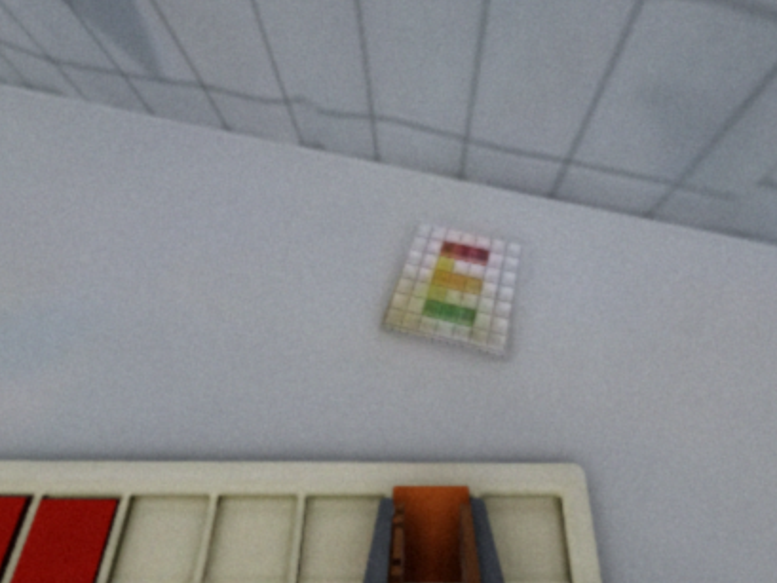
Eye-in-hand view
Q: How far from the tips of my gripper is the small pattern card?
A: approx. 8.8 centimeters
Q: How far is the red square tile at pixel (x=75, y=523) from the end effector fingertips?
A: approx. 11.5 centimeters
